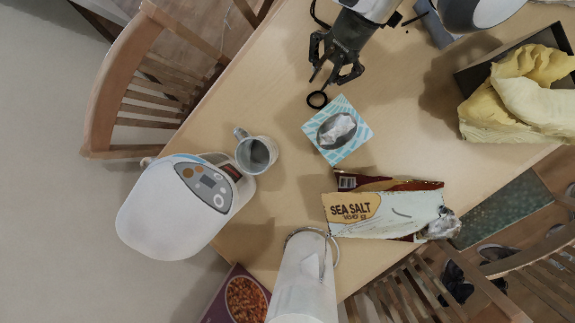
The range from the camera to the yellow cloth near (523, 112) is 370 mm.
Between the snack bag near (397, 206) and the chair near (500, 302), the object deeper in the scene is the chair.
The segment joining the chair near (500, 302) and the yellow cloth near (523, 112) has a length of 475 mm.
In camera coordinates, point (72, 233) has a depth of 474 mm.
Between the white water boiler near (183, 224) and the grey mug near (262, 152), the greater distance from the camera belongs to the grey mug.
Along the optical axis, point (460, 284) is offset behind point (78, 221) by 821 mm.
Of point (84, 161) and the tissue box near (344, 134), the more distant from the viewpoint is point (84, 161).
